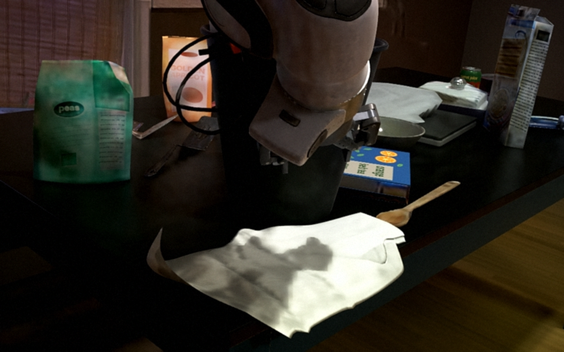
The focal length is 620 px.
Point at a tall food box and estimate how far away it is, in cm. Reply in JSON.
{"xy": [529, 57], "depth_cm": 138.4}
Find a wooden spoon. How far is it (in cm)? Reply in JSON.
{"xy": [391, 217], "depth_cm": 97.5}
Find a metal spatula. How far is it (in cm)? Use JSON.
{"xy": [204, 142], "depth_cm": 125.1}
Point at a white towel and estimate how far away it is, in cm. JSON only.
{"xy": [286, 274], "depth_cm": 77.0}
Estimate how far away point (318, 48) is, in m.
0.495
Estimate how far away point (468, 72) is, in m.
1.870
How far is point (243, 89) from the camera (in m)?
0.840
